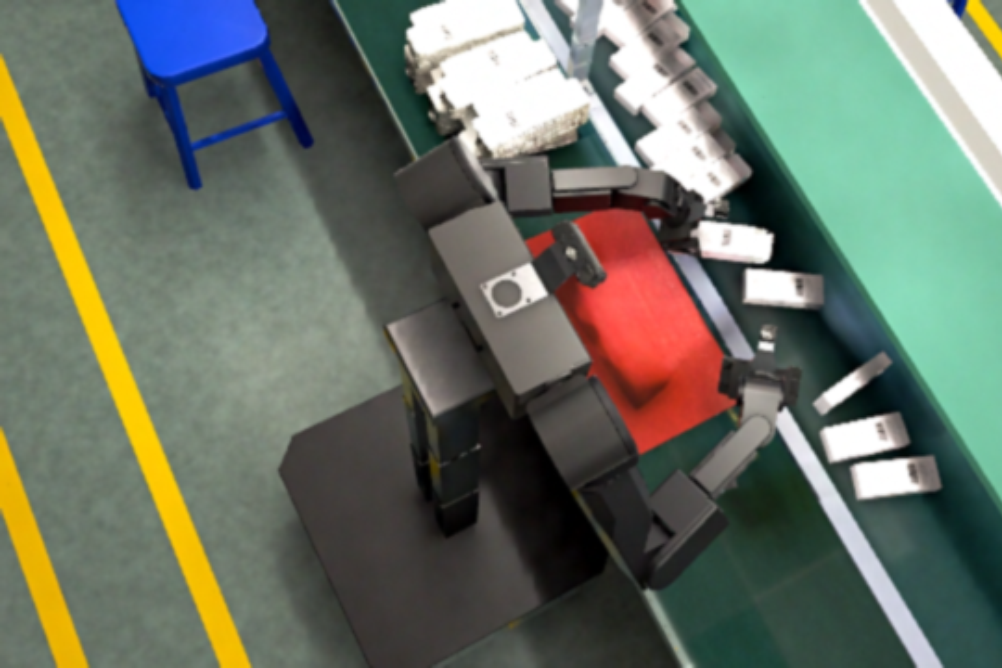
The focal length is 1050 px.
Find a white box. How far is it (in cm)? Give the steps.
Location: (770, 284)
Endpoints: (742, 285), (823, 292)
Apparent span = √((823 - 742)² + (292 - 285)²) = 81 px
Actual span ≈ 16.2 cm
Distance from the camera = focal length × actual span / apparent span = 1050 × 16.2 / 81 = 210.0 cm
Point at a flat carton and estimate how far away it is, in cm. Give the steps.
Location: (492, 73)
Endpoints: (444, 90), (545, 43)
Apparent span = √((545 - 444)² + (90 - 43)²) = 111 px
Actual span ≈ 22.5 cm
Distance from the camera = focal length × actual span / apparent span = 1050 × 22.5 / 111 = 212.8 cm
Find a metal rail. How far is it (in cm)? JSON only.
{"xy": [886, 602], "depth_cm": 189.1}
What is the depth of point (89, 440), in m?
2.584
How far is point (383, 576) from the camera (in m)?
2.319
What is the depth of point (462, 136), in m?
2.038
